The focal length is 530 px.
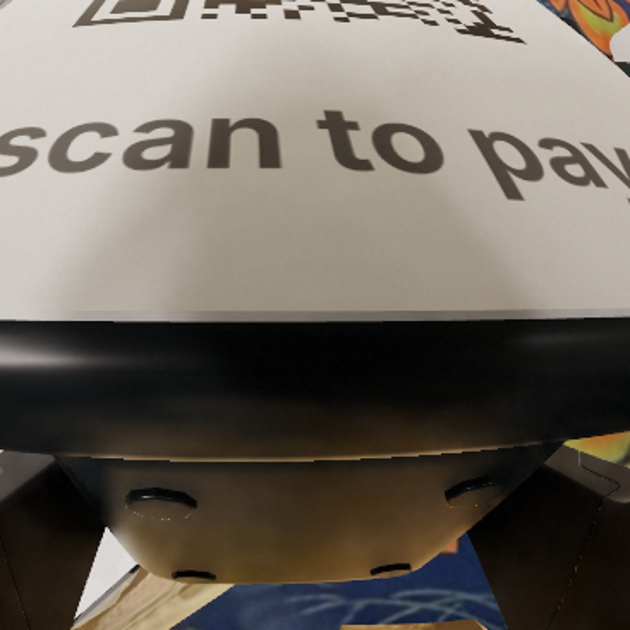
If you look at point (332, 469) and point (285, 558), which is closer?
point (332, 469)

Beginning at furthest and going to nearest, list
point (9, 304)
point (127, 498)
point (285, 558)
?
point (285, 558), point (127, 498), point (9, 304)

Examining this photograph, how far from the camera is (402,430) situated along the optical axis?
1.46 inches

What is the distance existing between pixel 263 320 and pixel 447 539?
6.2 cm

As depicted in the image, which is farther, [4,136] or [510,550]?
[510,550]

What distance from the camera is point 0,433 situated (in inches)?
1.35

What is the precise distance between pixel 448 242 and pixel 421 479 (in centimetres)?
2.7

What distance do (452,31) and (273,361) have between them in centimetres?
5.7

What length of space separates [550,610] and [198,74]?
88 millimetres

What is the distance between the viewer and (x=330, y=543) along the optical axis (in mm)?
69

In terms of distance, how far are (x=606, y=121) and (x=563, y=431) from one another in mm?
36

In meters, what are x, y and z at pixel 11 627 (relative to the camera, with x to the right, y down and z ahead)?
(-0.038, 0.042, 0.053)

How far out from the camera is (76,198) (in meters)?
0.04

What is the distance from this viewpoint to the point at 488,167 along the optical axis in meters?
0.04

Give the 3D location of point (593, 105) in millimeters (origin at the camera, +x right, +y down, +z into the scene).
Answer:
(34, -24, 55)

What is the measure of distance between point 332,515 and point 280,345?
0.116 ft

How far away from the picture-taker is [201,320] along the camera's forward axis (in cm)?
3.0

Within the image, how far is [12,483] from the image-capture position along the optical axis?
2.36 inches

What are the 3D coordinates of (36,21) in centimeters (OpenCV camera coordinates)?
(-3.8, -4.2, 6.0)

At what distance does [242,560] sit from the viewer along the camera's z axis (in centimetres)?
7.5

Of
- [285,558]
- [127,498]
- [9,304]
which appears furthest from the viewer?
[285,558]

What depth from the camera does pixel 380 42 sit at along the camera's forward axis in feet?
0.19

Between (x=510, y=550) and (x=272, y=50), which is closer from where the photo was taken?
(x=272, y=50)
